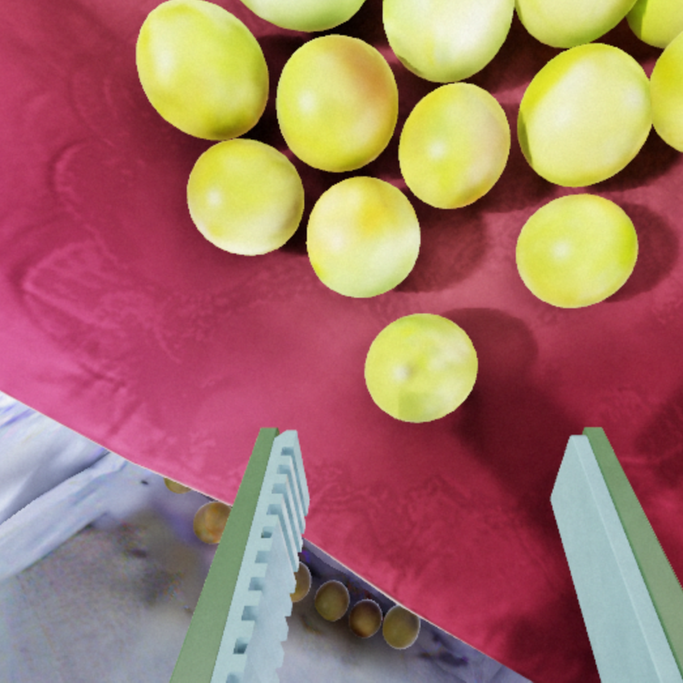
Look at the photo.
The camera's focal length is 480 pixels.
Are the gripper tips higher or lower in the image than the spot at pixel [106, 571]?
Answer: In the image, the gripper tips appear higher than the spot at pixel [106, 571].
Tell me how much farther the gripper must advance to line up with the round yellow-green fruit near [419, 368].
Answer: Estimated 2.8 centimeters.
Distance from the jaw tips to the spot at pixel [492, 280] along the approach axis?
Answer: About 7.0 centimeters, forward only.
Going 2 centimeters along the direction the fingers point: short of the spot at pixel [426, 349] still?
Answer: yes
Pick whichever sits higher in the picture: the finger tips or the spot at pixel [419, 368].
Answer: The spot at pixel [419, 368] is higher in the picture.
